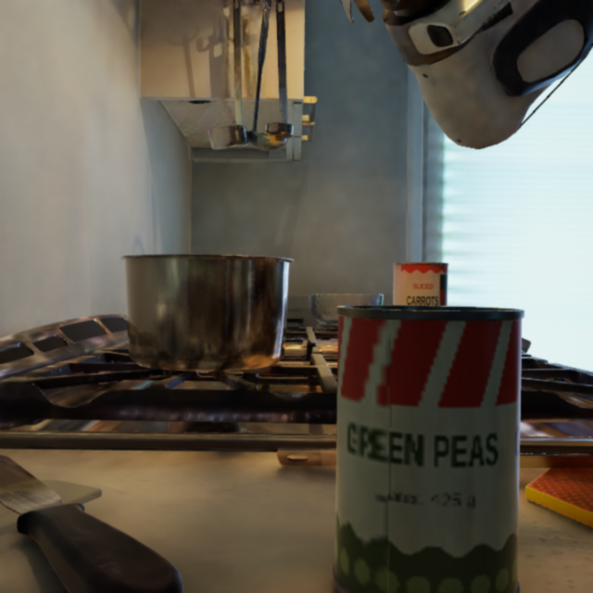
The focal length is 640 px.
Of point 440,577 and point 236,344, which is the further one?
point 236,344

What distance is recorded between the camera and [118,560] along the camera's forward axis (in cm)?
23.7

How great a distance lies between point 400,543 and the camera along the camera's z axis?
23.3 centimetres

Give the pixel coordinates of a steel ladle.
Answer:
(235, 136)

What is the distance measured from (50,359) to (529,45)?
1.818 ft

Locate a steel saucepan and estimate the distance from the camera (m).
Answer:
(208, 318), 0.564 m

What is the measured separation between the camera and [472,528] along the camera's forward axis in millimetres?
231

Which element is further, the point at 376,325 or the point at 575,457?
the point at 575,457

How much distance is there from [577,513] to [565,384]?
220 mm

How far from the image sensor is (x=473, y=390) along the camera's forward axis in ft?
0.76

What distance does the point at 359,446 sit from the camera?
244mm

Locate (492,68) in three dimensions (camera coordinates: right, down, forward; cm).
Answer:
(19.3, -22.4, 63.4)

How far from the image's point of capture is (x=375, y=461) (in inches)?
9.38

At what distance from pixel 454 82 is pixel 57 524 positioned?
0.54m

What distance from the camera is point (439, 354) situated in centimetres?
22.9

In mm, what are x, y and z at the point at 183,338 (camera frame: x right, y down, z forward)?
(-99, 37, 565)

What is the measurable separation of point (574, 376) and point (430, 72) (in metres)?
0.33

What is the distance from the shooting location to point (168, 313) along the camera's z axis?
22.32 inches

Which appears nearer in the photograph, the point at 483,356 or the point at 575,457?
the point at 483,356
